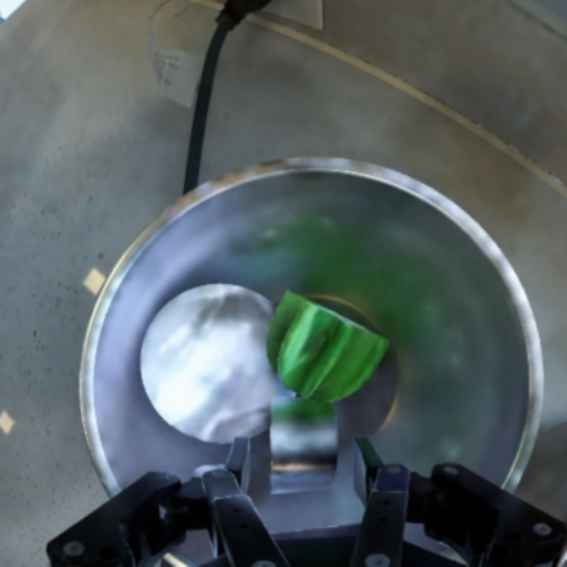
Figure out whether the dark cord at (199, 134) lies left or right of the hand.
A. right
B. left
B. left
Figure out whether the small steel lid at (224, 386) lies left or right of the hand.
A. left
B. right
A. left
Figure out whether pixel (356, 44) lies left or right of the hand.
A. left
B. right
B. right
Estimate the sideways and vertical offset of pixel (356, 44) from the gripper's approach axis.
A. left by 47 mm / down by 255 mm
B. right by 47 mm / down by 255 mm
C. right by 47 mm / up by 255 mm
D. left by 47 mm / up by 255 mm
C. right by 47 mm / up by 255 mm
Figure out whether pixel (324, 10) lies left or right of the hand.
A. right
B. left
A. right
